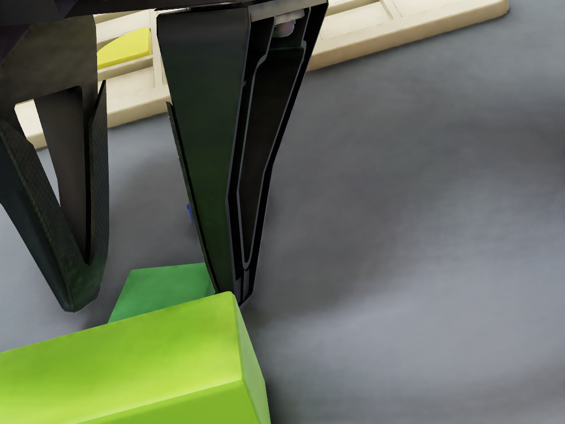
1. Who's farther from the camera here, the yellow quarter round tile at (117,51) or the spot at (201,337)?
The yellow quarter round tile at (117,51) is further.
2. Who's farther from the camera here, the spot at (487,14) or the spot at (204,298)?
The spot at (487,14) is further.
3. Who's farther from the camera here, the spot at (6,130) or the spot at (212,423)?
The spot at (6,130) is further.
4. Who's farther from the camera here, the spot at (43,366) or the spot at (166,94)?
The spot at (166,94) is further.
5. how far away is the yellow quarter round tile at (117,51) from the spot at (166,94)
Looks like 0.049 meters.
